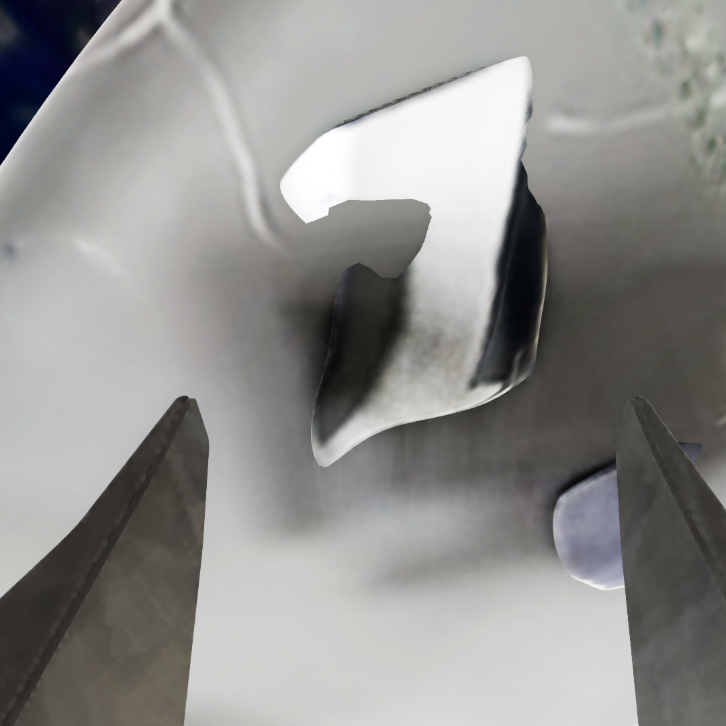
The point at (581, 651) is on the left or the right of the end effector?
Options: left | right
-> right
how far is the fabric scrap near (460, 328) off the gripper centerline, left or right?
-> right by 0.4 in
does the point at (406, 148) fall within 3.8 in of gripper tips
Options: No | Yes
-> Yes
If the end effector travels 0.6 in straight along where it's pointed, does it stop short of the fabric scrap near (460, 328)?
Options: No | Yes
-> Yes
Give the straight-line distance between the point at (92, 491) and the tool tip.
Options: 3.6 in | 7.7 in
-> 3.6 in
